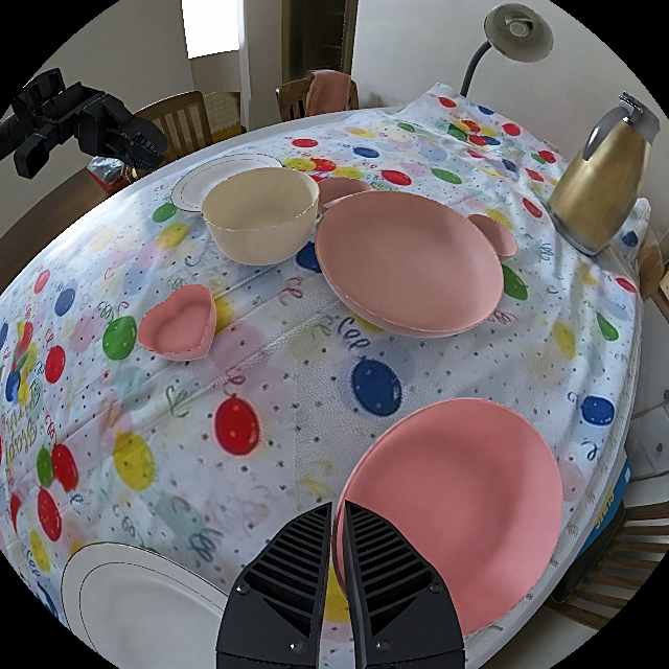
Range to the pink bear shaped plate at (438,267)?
253 millimetres
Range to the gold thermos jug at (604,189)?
216 millimetres
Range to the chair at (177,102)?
744 millimetres
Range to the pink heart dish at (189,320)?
212 millimetres
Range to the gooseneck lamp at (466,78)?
421 millimetres
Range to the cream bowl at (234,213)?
259 millimetres
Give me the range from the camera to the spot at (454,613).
37 millimetres
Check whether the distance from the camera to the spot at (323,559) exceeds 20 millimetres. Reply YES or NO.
YES
